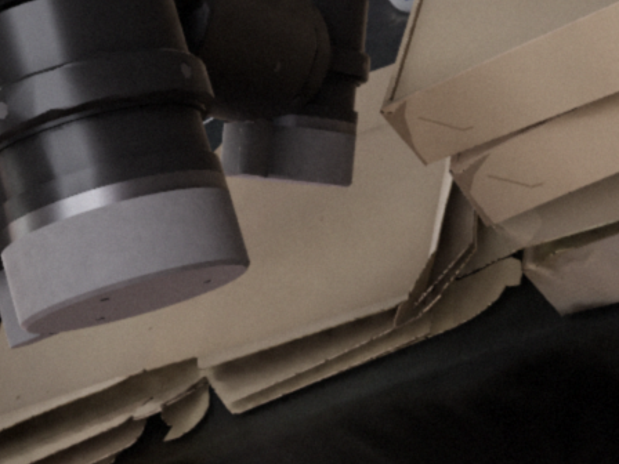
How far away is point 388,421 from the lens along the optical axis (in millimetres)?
1311

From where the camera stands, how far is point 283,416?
1.361m

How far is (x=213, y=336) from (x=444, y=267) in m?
0.242

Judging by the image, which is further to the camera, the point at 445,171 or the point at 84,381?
the point at 84,381

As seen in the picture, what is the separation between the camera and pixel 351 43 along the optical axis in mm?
897

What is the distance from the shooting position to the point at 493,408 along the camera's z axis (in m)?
1.262

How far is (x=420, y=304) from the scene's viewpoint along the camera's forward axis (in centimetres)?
131.5

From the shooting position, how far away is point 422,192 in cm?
142.5

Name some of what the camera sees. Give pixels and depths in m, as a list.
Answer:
- tan cardboard box (499, 8): 1.104 m

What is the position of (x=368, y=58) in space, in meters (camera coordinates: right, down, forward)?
(0.032, -0.096, 0.908)

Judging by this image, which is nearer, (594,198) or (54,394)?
(594,198)

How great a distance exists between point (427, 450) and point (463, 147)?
1.015 feet

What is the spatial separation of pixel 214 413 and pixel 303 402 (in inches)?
3.92

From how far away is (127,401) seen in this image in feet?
4.893

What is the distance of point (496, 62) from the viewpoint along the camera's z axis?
1066mm

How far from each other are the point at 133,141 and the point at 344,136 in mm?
290

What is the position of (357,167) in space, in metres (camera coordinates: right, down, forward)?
(0.044, -0.059, 1.511)

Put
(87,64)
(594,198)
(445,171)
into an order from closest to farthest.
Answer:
1. (87,64)
2. (594,198)
3. (445,171)
